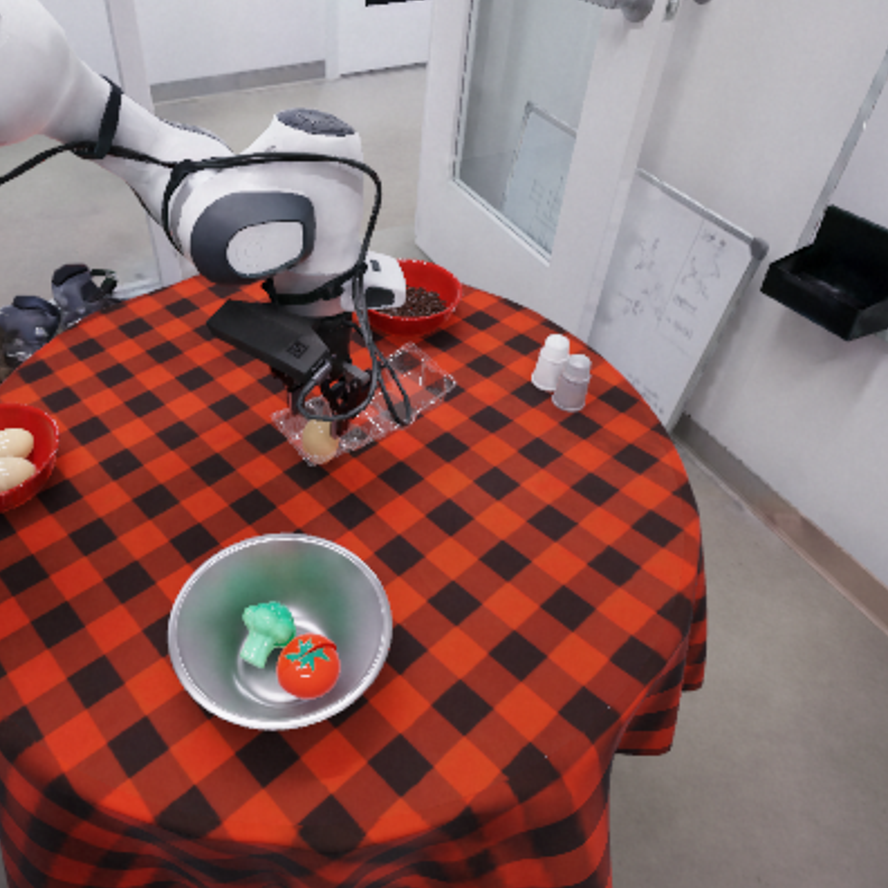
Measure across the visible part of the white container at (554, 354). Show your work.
Physical size ≈ 7.7 cm
Endpoints: (540, 388), (562, 336)
Size in pixels = √((562 - 540)² + (388 - 336)²) = 56 px
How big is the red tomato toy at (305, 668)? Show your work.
Physical size ≈ 5.9 cm
Endpoints: (284, 690), (331, 643)
Size in pixels = √((331 - 284)² + (690 - 643)²) = 66 px
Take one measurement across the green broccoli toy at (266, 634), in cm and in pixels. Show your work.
Physical size ≈ 4.5 cm
Endpoints: (248, 633), (295, 636)
Size in pixels = √((295 - 248)² + (636 - 633)²) = 47 px
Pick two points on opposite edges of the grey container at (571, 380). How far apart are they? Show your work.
Physical size ≈ 7.6 cm
Endpoints: (566, 409), (577, 354)
Size in pixels = √((577 - 566)² + (409 - 354)²) = 56 px
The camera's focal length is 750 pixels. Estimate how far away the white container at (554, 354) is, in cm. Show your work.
Distance from the camera = focal length · physical size / size in pixels = 750 · 7.7 / 56 = 103.1 cm
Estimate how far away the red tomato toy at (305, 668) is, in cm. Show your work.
Distance from the camera = focal length · physical size / size in pixels = 750 · 5.9 / 66 = 67.0 cm
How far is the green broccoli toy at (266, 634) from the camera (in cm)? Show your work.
Distance from the camera = focal length · physical size / size in pixels = 750 · 4.5 / 47 = 71.8 cm
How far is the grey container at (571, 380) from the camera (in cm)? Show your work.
Distance from the camera = focal length · physical size / size in pixels = 750 · 7.6 / 56 = 101.8 cm
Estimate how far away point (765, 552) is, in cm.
173.3
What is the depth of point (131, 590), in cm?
78.3
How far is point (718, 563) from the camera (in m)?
1.71
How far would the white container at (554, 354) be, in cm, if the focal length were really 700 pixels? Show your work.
Distance from the camera = focal length · physical size / size in pixels = 700 · 7.7 / 56 = 96.2 cm
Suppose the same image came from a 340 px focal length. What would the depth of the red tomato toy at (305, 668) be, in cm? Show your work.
Distance from the camera = focal length · physical size / size in pixels = 340 · 5.9 / 66 = 30.4 cm
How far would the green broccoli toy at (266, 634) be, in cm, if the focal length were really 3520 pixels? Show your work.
Distance from the camera = focal length · physical size / size in pixels = 3520 · 4.5 / 47 = 337.0 cm
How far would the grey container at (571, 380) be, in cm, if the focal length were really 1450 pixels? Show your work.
Distance from the camera = focal length · physical size / size in pixels = 1450 · 7.6 / 56 = 196.8 cm
